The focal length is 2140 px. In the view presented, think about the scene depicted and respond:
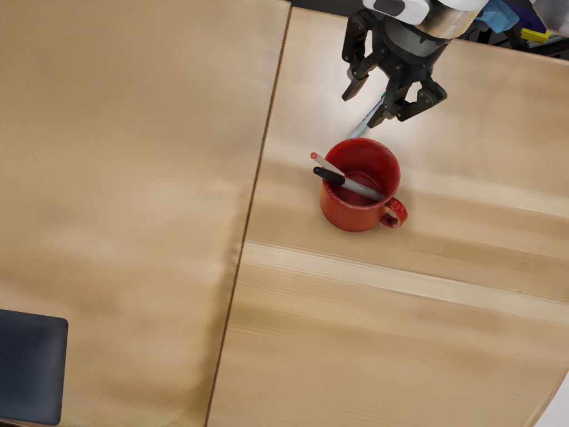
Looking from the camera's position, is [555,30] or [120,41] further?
[120,41]

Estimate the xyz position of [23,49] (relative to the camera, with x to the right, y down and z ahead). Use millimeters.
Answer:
(-309, -194, 2527)

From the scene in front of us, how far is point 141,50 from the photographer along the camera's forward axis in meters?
2.538

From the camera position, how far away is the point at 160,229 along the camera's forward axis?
8.044ft

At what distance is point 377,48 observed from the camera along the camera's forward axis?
2.303 meters

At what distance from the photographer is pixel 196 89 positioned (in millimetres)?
2524

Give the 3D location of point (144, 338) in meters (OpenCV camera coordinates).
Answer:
(-0.157, 0.140, 2.399)

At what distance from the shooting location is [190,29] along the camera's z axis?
255.4cm

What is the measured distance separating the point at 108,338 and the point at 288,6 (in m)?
0.474

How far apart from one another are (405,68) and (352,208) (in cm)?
18.7

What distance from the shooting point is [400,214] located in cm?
241.2

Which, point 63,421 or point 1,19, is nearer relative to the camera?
point 63,421

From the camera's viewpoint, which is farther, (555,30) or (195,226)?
(195,226)

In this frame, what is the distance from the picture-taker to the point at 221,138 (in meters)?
2.502

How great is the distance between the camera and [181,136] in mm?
2499

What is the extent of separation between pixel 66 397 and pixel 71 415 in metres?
0.022

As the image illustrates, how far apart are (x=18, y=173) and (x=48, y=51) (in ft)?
0.524
